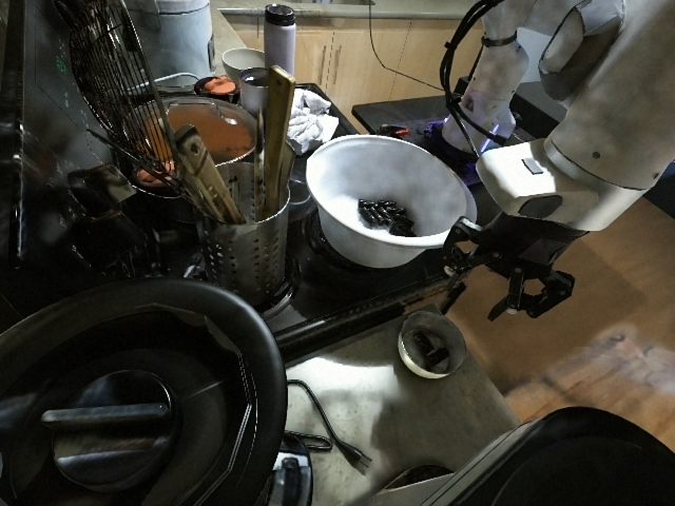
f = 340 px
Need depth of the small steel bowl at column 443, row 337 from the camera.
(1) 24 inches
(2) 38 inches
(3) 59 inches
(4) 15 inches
1
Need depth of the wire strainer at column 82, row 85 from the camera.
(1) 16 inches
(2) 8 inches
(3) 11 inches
3
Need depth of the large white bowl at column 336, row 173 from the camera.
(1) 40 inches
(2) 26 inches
2
